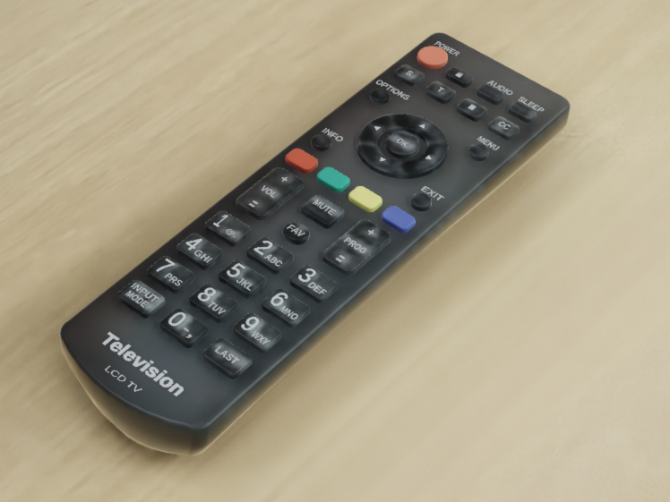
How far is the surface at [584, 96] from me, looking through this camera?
0.547 m

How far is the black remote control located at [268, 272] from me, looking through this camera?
0.458 m

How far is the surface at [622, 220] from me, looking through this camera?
0.510 m

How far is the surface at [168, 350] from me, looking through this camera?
0.440 m

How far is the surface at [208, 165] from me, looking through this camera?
0.521 m

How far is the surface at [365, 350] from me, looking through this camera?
0.474 m

